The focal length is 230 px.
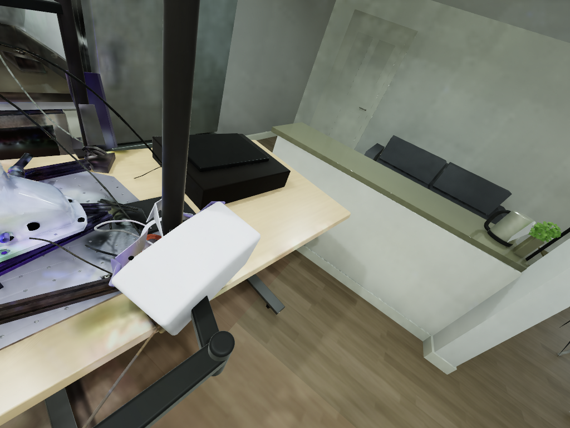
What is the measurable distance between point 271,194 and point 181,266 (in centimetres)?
76.4

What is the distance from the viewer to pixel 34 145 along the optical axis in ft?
3.659

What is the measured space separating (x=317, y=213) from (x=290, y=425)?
106.4 centimetres

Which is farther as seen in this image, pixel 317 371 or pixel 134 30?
pixel 317 371

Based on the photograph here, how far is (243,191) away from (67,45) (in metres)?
0.611

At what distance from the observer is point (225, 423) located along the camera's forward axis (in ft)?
3.502

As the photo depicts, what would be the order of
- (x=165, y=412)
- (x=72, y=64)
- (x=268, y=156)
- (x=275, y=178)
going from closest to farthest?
(x=165, y=412) → (x=72, y=64) → (x=275, y=178) → (x=268, y=156)

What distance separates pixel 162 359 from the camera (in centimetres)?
117.4

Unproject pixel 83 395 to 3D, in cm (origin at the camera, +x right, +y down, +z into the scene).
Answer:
(-86.6, 78.2, 98.9)

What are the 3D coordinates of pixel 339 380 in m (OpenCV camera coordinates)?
(0.328, 0.996, 1.374)

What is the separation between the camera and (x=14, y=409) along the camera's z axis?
0.343 meters

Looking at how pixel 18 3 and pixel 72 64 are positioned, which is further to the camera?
pixel 72 64

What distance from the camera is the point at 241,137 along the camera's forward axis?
3.556 feet

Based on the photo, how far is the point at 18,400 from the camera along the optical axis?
1.139 ft

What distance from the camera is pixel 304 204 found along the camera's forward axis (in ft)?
3.411

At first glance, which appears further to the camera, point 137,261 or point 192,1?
point 137,261

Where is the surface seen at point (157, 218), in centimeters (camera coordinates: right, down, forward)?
(-19.1, 0.6, 34.4)

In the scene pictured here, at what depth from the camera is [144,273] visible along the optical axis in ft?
0.832

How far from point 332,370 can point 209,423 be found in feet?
2.395

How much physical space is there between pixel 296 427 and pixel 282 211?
109.0 centimetres

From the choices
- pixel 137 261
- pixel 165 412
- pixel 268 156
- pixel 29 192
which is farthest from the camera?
pixel 268 156

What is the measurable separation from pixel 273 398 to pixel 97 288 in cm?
114.2

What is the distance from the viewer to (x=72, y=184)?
675 millimetres
